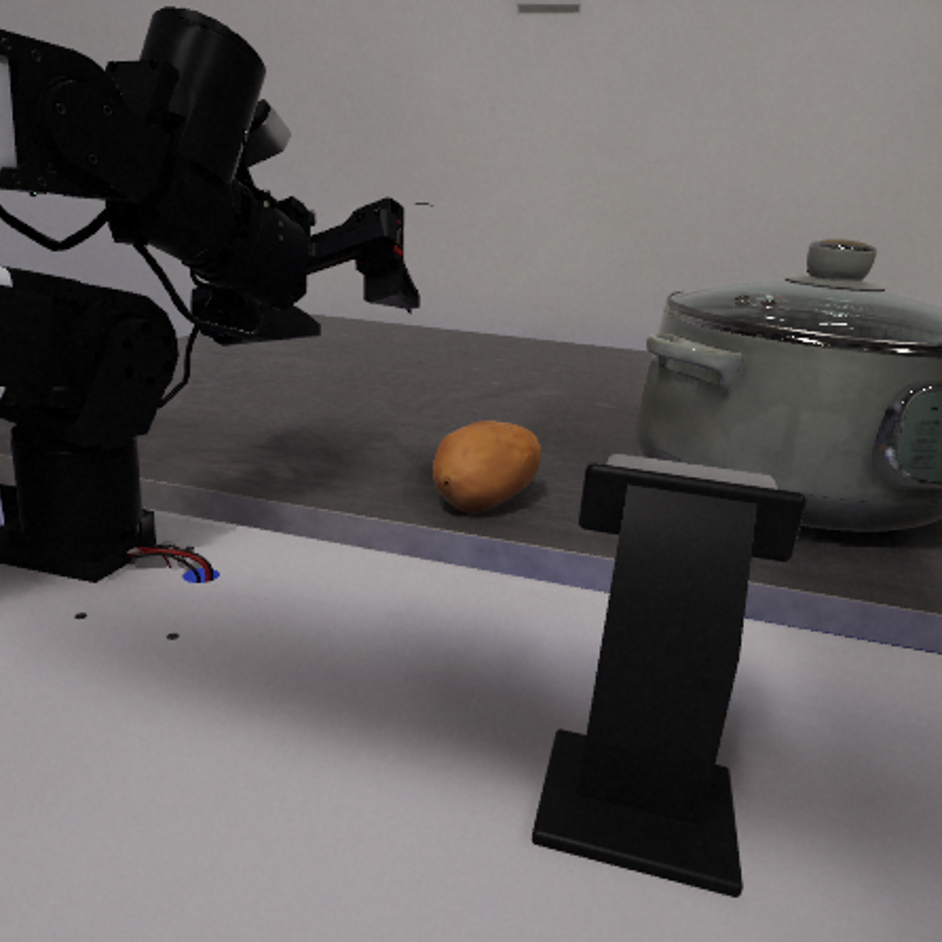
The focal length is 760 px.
[request] open gripper how much for the orange brown potato in cm? Tell me briefly.
[reply] About 5.9cm across.
[request] Range to the grey green electric pot at (924, 446) in cm? Tell me briefly.
[reply] It's roughly 48.0cm from the lens.
[request] Compute the norm of the vector from the clear glass lid at (843, 267) to the orange brown potato at (501, 472). [cm] Tell me briefly.
[reply] Approximately 29.0cm.
